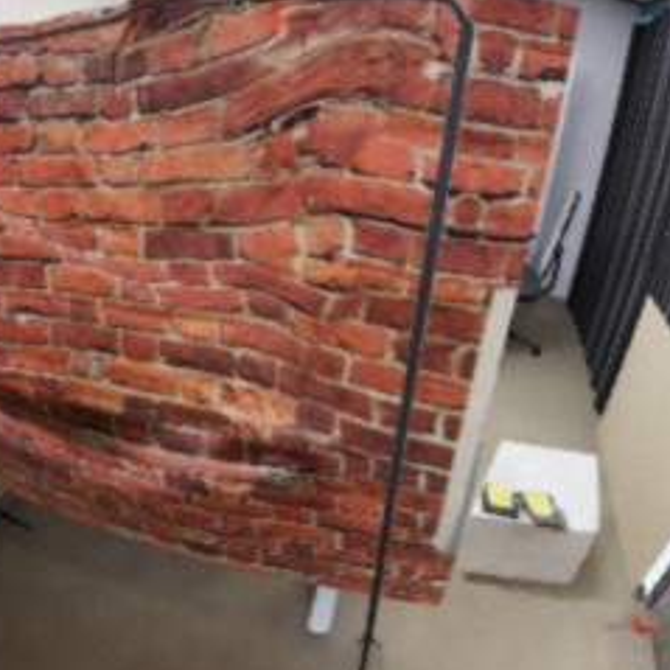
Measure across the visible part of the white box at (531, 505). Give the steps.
Actual span ≈ 51.8 cm
Edge pixels: (520, 580), (541, 448)
Span in the image = √((541 - 520)² + (580 - 448)²) = 134 px
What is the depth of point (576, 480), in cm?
198.1
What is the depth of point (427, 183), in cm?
73.1
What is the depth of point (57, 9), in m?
1.442
